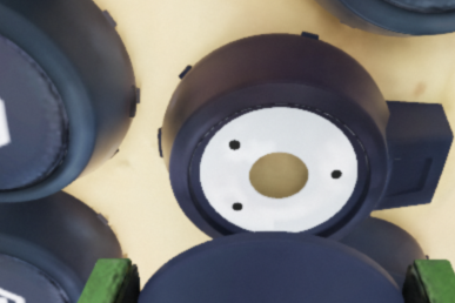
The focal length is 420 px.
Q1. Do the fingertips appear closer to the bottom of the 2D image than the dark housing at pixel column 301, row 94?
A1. yes

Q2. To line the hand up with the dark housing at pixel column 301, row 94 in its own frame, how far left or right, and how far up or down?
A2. 0.4 inches to the right and 0.9 inches up

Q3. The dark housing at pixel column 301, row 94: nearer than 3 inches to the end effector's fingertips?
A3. yes

